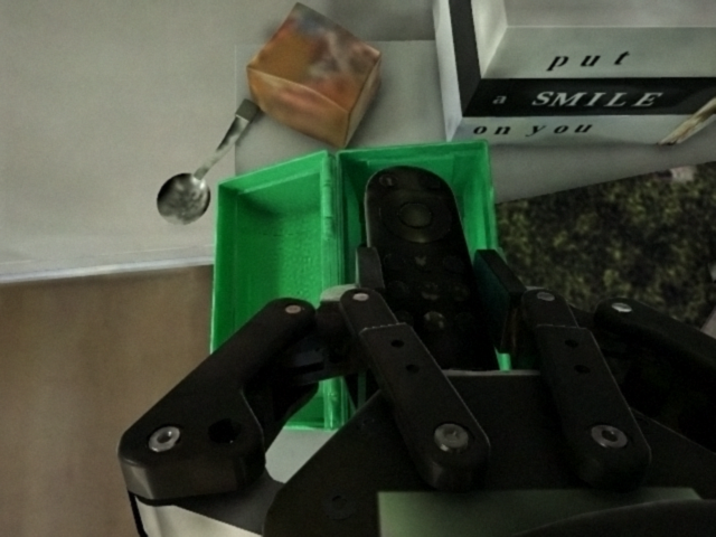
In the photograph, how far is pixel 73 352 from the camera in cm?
84.3

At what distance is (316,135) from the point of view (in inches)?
11.86

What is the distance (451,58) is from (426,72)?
0.035m

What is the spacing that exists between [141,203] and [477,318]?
1.901 ft

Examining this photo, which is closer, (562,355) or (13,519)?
(562,355)

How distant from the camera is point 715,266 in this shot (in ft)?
0.821

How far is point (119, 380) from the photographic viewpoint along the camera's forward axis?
0.835 metres

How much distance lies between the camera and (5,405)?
0.815 metres

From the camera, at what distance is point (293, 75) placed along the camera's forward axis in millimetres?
275

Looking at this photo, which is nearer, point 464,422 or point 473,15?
point 464,422

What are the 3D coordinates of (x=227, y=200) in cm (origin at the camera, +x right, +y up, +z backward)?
(-7.8, 4.1, -27.1)

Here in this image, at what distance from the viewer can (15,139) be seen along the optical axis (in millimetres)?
442

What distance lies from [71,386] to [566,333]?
94.8 cm

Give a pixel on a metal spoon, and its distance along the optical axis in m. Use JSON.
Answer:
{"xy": [181, 196], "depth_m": 0.285}

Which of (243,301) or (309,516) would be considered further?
(243,301)

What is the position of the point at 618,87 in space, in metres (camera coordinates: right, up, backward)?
(0.144, 0.100, -0.250)

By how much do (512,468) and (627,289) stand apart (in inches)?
9.85

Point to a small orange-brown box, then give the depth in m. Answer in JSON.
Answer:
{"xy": [317, 56], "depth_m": 0.280}

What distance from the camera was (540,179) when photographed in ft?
1.008
